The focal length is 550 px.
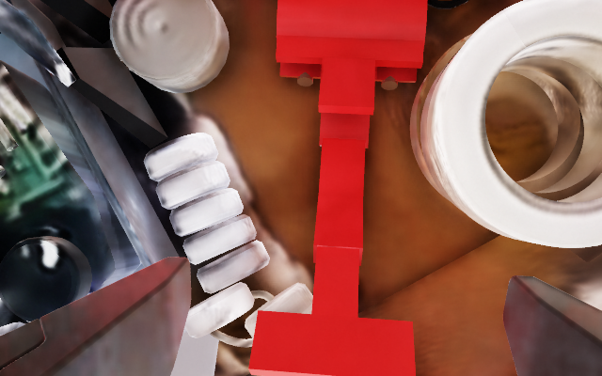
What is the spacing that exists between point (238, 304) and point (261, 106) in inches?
3.30

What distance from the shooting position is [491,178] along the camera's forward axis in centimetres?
16.3

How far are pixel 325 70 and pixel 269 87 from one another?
0.04 metres

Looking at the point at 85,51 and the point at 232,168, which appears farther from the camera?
the point at 232,168

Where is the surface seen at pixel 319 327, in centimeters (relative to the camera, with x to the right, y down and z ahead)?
(0.6, 4.4, 17.5)

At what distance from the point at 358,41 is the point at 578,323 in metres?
0.15

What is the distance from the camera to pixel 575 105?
8.24 inches

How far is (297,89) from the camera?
23.5 centimetres

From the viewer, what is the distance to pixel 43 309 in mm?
172

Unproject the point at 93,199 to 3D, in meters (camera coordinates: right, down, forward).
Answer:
(-0.069, 0.004, 0.184)

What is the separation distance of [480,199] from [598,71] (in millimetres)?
63

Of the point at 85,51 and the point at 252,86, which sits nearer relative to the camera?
the point at 85,51

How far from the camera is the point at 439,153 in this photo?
0.17 meters

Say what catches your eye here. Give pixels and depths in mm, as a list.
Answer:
- white tape roll (563, 35): 162 mm

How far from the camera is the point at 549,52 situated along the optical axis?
0.591 feet

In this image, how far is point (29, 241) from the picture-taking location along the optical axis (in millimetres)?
173

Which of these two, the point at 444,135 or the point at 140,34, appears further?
the point at 140,34

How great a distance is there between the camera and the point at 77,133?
0.637ft
